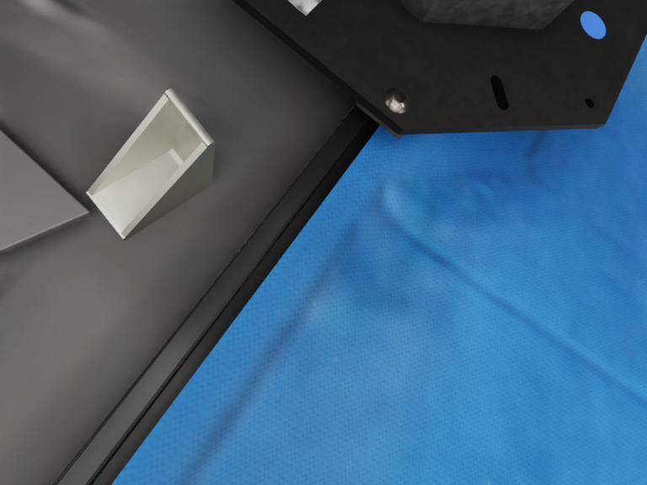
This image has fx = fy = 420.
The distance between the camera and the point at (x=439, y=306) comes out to 16.8 centimetres.
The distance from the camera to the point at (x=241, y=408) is 12.6 centimetres.
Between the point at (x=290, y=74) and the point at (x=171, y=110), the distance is 6.7 centimetres.
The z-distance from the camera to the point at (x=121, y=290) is 13.8 centimetres.
